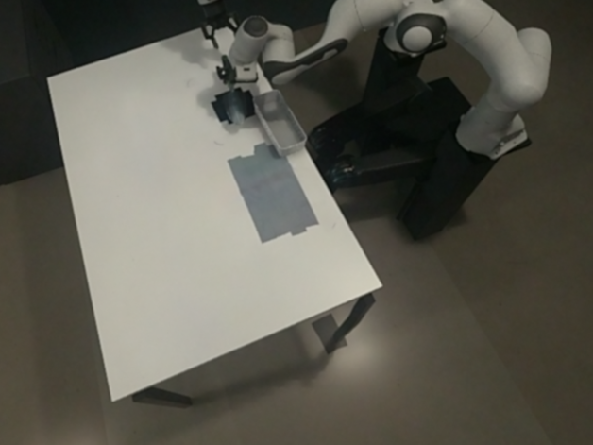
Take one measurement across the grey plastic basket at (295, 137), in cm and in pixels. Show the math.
Physical span ≈ 10.9 cm
Edges: (265, 130), (293, 114)
Span in the image = √((293 − 265)² + (130 − 114)²) = 32 px
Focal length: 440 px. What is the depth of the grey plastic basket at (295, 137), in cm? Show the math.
Distance = focal length × physical span / span in the image = 440 × 10.9 / 32 = 149.9 cm
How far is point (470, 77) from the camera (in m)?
2.550
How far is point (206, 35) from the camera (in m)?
1.559
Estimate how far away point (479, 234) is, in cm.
207.3
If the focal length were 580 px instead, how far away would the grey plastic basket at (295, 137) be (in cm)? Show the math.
Distance = focal length × physical span / span in the image = 580 × 10.9 / 32 = 197.6 cm
